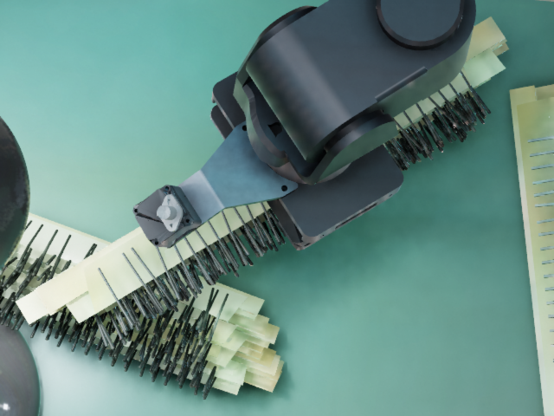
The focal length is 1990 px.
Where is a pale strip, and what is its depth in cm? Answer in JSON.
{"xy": [31, 309], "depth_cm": 115.5}
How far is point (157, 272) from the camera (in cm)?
115.2
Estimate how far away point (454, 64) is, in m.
1.012
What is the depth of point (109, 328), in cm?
118.7
